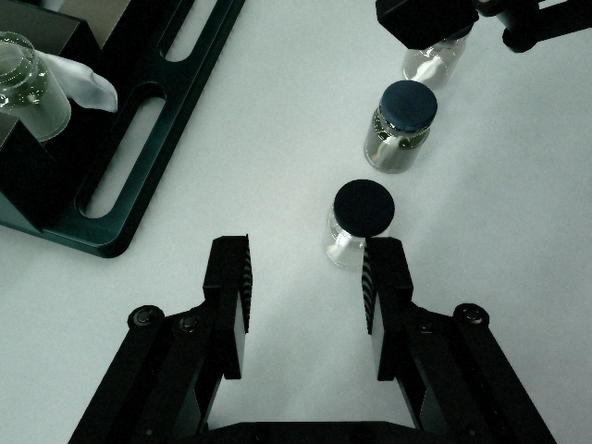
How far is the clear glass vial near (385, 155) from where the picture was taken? 191 mm.
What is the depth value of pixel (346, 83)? 218 mm.
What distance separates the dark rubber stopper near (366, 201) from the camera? 161 mm.
